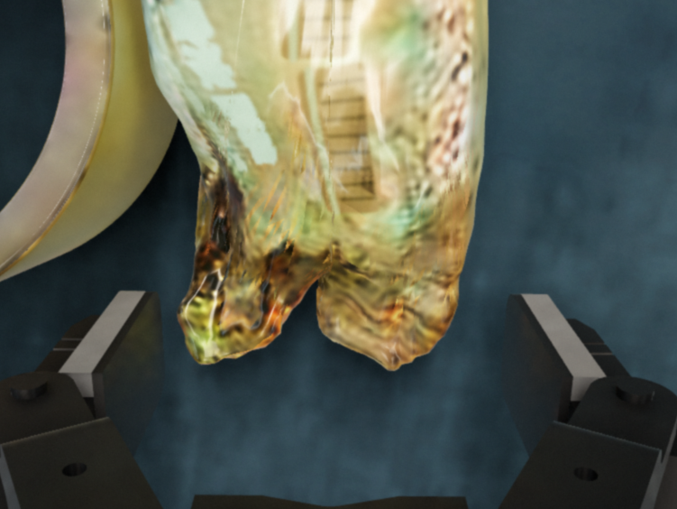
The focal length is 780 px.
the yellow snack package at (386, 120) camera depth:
120mm
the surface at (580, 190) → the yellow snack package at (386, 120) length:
73mm
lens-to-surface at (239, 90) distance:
126mm
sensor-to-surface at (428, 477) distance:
186mm
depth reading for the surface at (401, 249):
130mm
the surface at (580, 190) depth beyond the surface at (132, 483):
96mm
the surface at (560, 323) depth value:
134mm
